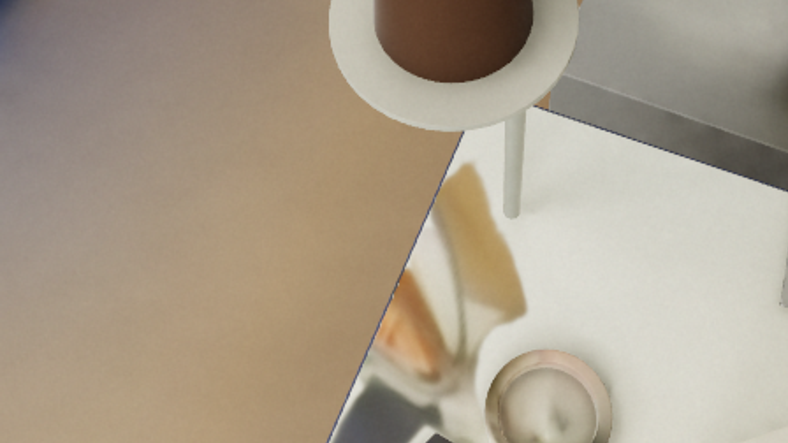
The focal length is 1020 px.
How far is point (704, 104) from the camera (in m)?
1.025
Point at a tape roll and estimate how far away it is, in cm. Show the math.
Pixel: (547, 419)
Edge pixels: (484, 417), (611, 417)
Size in the image = 611 − 484 = 127 px
Real size ≈ 8.8 cm
Depth = focal length × real size / size in the image = 1020 × 8.8 / 127 = 70.7 cm
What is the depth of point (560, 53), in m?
0.397
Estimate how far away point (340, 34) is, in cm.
40.5
